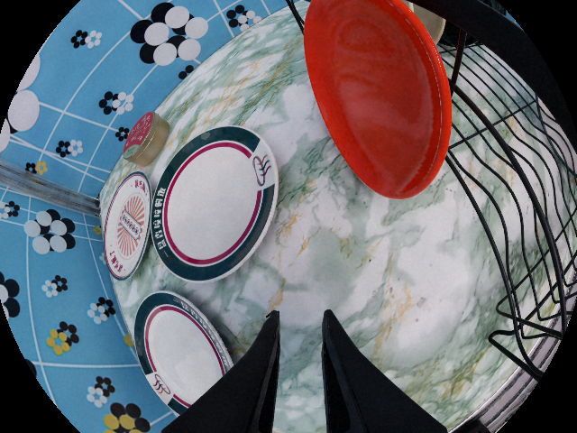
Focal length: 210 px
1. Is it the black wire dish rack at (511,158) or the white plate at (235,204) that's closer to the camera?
the black wire dish rack
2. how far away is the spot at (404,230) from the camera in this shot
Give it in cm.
~15.3 cm
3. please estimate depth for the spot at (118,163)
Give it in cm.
~35.7 cm
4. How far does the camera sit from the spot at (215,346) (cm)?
~16.8 cm
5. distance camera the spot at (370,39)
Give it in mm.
~82 mm
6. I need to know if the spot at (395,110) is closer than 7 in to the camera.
yes
